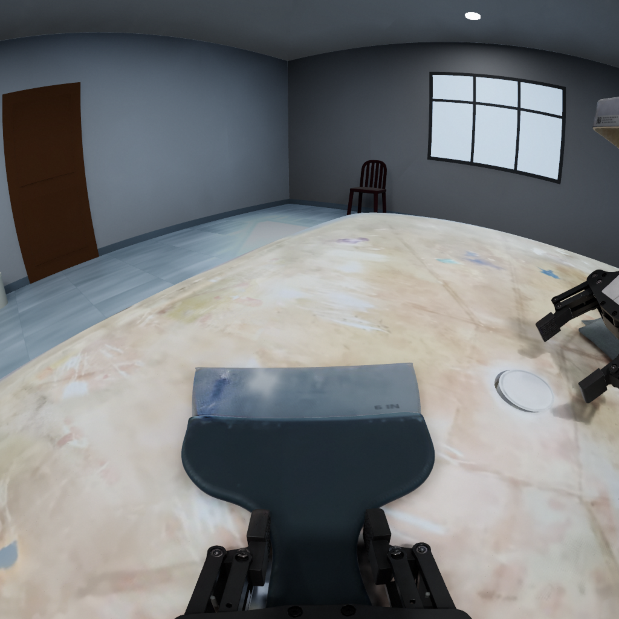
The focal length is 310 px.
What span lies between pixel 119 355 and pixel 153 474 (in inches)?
5.48

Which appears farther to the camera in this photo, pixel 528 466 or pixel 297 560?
pixel 528 466

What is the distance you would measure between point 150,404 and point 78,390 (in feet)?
0.241

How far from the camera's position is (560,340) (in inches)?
10.13

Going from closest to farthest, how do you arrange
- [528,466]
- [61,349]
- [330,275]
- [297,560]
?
1. [297,560]
2. [528,466]
3. [61,349]
4. [330,275]

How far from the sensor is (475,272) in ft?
1.382

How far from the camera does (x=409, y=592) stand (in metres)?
0.070

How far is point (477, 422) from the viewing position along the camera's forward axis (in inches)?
7.00

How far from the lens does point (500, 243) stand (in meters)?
0.592

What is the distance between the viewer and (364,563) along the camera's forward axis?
10.6cm

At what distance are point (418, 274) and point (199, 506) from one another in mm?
377

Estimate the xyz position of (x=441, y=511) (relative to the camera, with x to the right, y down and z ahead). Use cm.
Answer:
(6.7, 10.2, 12.7)

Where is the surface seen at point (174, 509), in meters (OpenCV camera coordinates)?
(-0.069, 0.103, 0.127)

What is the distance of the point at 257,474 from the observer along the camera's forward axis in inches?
5.63

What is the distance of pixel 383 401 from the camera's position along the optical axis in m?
0.196

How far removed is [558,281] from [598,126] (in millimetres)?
375

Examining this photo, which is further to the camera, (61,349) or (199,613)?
(61,349)
